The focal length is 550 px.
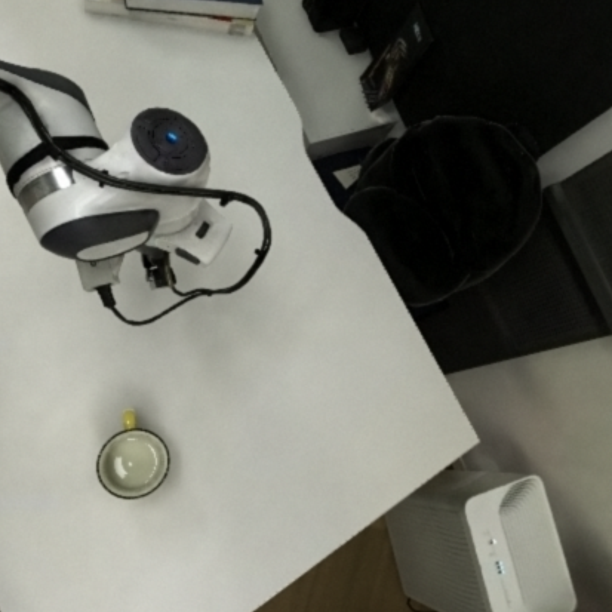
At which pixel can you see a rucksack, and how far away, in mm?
(471, 208), 1024 mm

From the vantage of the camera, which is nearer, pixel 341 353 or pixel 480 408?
pixel 341 353

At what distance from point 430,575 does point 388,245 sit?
3.107ft

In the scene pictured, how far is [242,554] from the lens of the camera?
87.9 cm

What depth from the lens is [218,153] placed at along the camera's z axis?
1.037m

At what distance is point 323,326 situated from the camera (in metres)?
1.015

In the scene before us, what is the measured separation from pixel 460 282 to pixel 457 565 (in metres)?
0.722

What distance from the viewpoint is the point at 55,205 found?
0.511 metres

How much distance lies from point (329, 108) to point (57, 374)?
2.856 ft

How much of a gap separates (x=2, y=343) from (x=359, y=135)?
927mm

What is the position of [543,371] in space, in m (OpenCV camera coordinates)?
(0.575, 0.160, 1.290)

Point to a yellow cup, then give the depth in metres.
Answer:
(142,467), 0.863 metres

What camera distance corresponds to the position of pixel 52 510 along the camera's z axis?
0.822m

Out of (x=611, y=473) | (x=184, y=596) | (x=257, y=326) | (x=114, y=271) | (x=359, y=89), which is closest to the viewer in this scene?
(x=114, y=271)

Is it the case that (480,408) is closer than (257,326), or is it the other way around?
(257,326)

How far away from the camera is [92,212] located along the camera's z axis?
51.7 cm

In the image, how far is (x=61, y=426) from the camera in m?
0.853

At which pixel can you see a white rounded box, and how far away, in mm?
(443, 541), 1369 mm

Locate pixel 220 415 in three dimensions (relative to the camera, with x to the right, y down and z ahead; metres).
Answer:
(-0.139, 0.184, 0.923)

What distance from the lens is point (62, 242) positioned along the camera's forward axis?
0.524m
